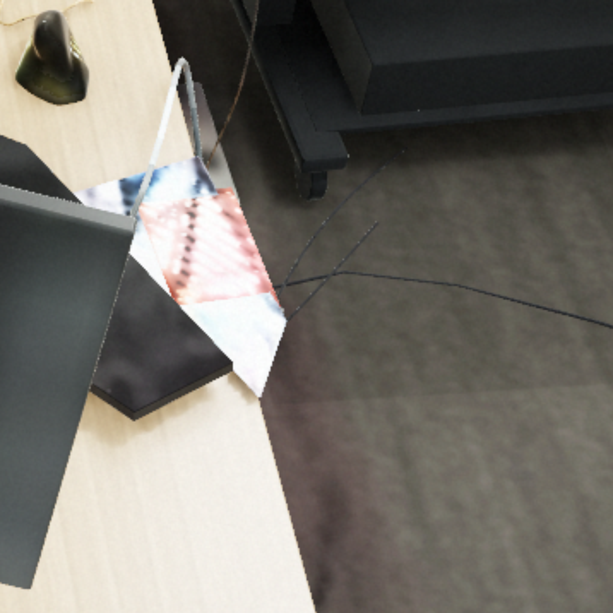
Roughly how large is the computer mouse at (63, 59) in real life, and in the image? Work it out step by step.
Physical span ≈ 6.5 cm
Opposite edges: (26, 46), (88, 69)
Span in pixels = sqrt((88 - 26)^2 + (69 - 46)^2) = 66 px
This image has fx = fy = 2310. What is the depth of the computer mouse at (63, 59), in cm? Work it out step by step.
Distance = focal length * physical span / span in pixels = 2310 * 6.5 / 66 = 227.5 cm
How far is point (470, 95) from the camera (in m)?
3.235
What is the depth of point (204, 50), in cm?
342.2
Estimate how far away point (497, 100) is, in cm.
325.9
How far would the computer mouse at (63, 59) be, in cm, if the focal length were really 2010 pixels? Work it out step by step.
Distance = focal length * physical span / span in pixels = 2010 * 6.5 / 66 = 198.0 cm
